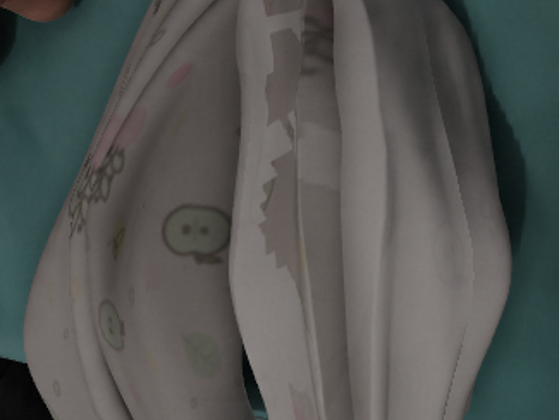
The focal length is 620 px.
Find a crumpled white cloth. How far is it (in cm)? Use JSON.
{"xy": [327, 183], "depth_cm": 17.3}
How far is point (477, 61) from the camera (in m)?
0.217
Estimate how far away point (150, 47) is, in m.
0.199
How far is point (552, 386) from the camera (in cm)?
21.0
